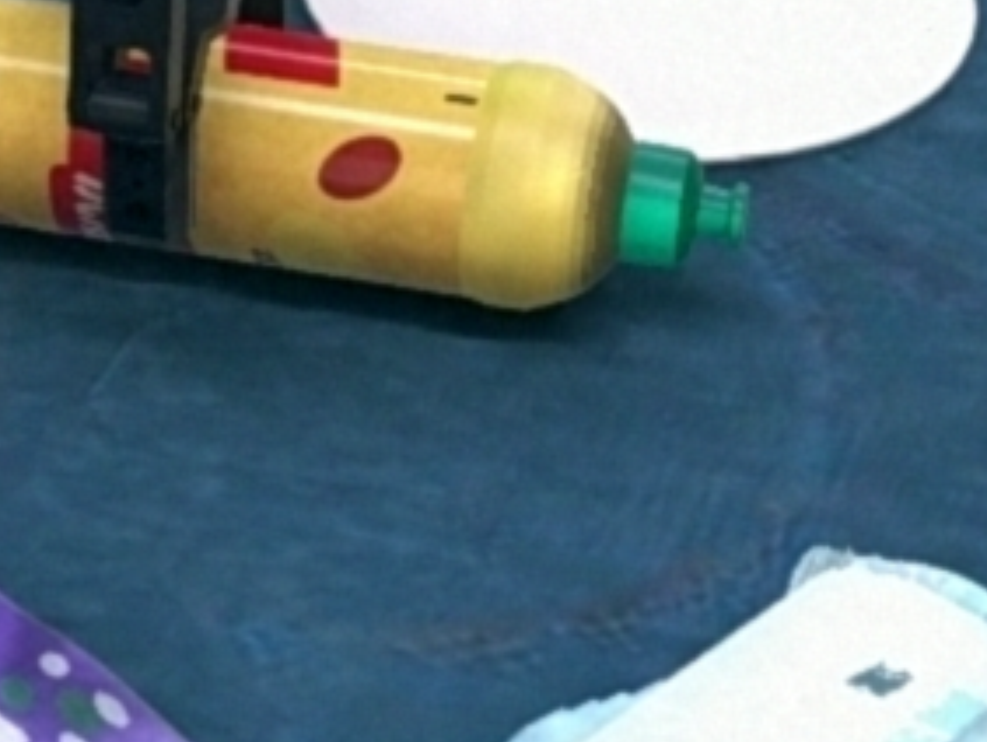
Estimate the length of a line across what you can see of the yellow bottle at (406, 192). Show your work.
Actual size: about 5.9 cm
Edges: (394, 282), (427, 52)
Size in the image = sqrt((427 - 394)^2 + (282 - 52)^2) = 232 px
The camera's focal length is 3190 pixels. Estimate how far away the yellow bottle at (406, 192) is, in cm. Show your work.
Distance = focal length * actual size / size in the image = 3190 * 5.9 / 232 = 81.1 cm
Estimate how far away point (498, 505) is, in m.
0.76
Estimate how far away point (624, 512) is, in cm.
75.9
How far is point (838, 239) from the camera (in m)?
0.86
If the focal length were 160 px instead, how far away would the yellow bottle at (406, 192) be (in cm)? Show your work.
Distance = focal length * actual size / size in the image = 160 * 5.9 / 232 = 4.1 cm
